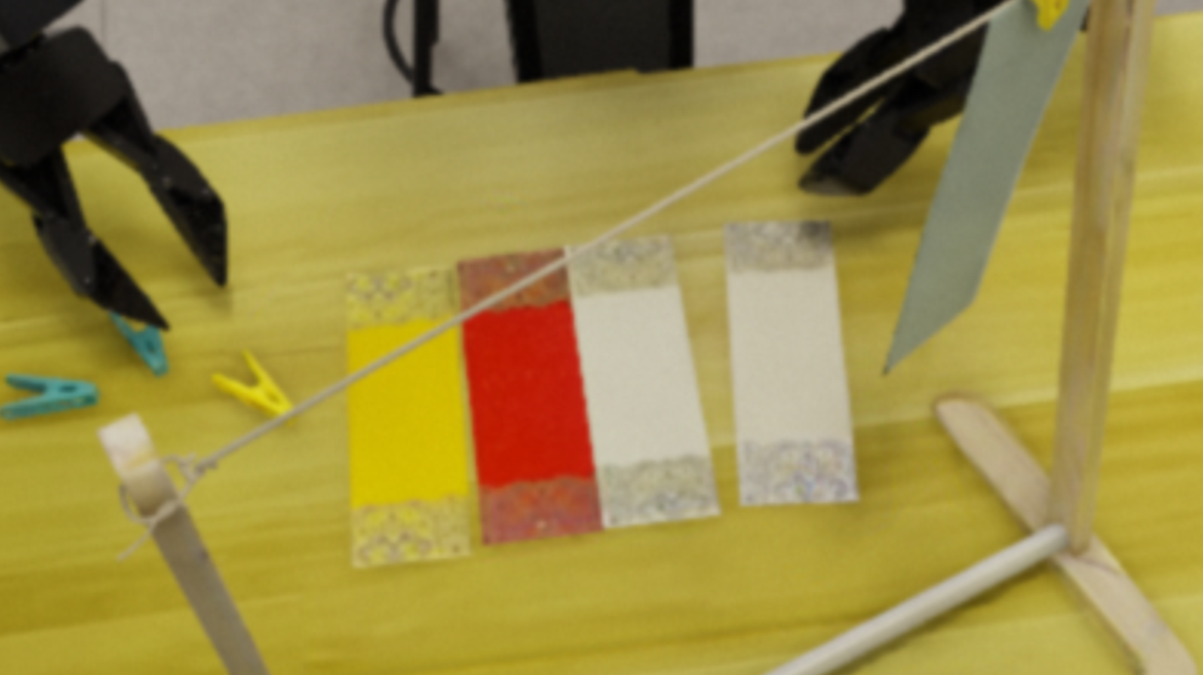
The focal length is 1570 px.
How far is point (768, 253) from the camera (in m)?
1.004
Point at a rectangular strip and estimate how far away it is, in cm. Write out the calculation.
Pixel: (799, 461)
Opposite edges: (730, 367), (843, 357)
Size in the image = sqrt((843 - 730)**2 + (367 - 357)**2) = 113 px
Physical size ~ 6.9 cm
Distance = focal length * physical size / size in the image = 1570 * 6.9 / 113 = 95.9 cm
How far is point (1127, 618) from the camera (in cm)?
86.8
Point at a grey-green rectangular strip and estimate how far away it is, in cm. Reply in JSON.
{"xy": [992, 173], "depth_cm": 65.7}
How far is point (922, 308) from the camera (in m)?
0.705
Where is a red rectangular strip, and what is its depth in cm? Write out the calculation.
Pixel: (532, 369)
Opposite edges: (469, 414), (585, 398)
Size in the image = sqrt((585 - 469)**2 + (414 - 398)**2) = 117 px
Physical size ~ 7.1 cm
Distance = focal length * physical size / size in the image = 1570 * 7.1 / 117 = 95.3 cm
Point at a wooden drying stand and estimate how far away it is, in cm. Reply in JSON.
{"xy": [1081, 363], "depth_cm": 77.2}
